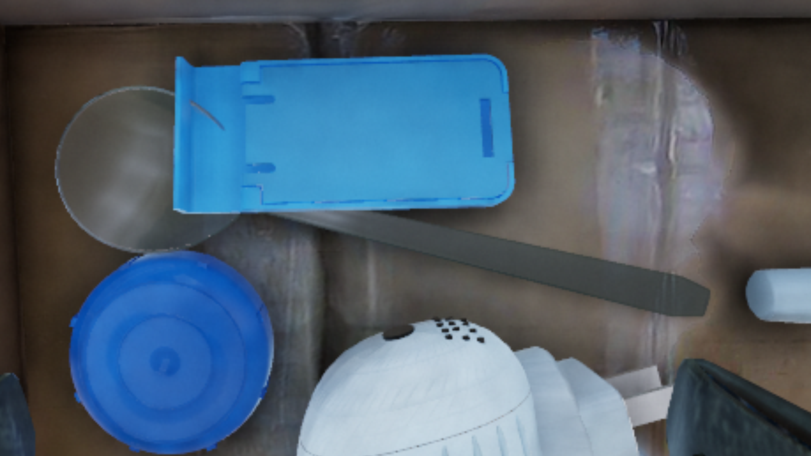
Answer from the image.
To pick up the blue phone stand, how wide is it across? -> 0.037 m
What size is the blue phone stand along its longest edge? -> 0.079 m
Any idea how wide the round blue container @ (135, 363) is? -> 0.049 m
